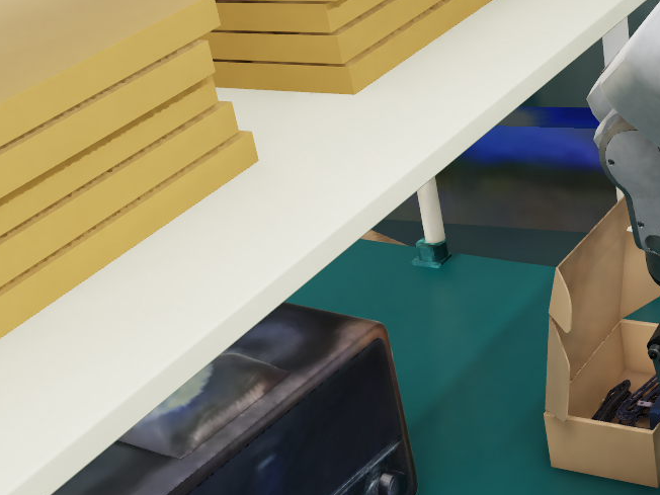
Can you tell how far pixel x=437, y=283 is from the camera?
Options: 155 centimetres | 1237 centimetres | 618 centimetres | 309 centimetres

155 centimetres

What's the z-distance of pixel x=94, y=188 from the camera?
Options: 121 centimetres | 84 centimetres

84 centimetres

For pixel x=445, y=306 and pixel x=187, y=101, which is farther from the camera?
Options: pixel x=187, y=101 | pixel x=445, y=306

pixel x=445, y=306

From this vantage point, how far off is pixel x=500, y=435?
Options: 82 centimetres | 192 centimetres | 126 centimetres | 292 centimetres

126 centimetres

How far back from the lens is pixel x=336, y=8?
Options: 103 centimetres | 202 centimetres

103 centimetres

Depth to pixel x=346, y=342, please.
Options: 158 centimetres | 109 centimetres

109 centimetres

